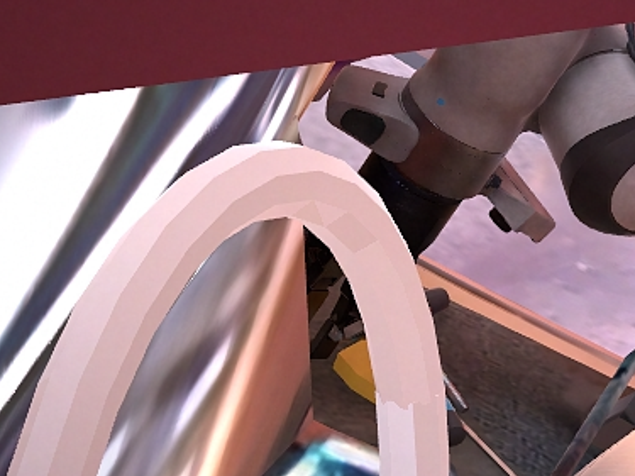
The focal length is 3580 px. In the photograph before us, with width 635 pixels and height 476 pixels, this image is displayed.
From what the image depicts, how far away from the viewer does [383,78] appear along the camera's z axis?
2.592 m

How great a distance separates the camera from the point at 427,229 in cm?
259.1

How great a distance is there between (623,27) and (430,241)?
8.25 inches

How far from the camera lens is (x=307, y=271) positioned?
2.663 meters

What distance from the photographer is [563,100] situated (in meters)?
2.541

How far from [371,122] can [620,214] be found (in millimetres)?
192

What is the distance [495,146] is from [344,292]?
0.559 ft

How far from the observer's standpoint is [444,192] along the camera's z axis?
256.1 centimetres

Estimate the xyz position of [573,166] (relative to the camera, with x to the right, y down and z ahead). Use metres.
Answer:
(0.179, -0.050, 2.506)

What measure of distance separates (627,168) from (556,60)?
0.094 meters

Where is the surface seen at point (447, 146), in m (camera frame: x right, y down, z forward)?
(0.092, -0.065, 2.540)

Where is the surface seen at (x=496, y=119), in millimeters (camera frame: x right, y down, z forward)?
(127, -84, 2533)

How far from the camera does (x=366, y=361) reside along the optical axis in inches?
106.26

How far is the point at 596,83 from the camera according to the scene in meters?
2.531

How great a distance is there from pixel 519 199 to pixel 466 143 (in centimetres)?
9.6

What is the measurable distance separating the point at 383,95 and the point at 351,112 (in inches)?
1.21

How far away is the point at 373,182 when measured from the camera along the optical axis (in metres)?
2.583

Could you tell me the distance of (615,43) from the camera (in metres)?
2.551
